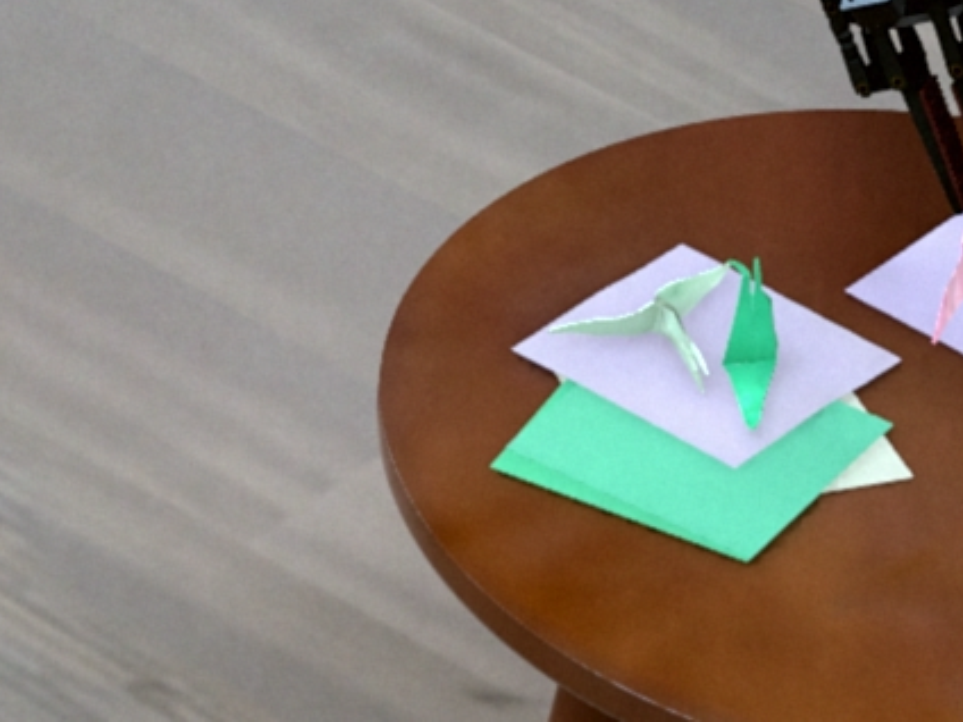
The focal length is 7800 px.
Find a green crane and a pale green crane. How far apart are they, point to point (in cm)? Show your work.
Green crane: at (750, 373), depth: about 403.7 cm
Pale green crane: at (668, 298), depth: about 406.2 cm
Difference in the image plane: about 5.7 cm
Depth difference = 406.2 - 403.7 = 2.5 cm
Total distance = sqrt(difference in the image plane^2 + depth difference^2) = sqrt(5.7^2 + 2.5^2) = 6.2 cm
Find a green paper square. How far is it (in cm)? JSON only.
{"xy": [555, 441], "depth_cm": 397.5}
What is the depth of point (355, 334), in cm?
507.2
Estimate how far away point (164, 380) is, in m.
5.00
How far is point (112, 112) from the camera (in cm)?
525.6
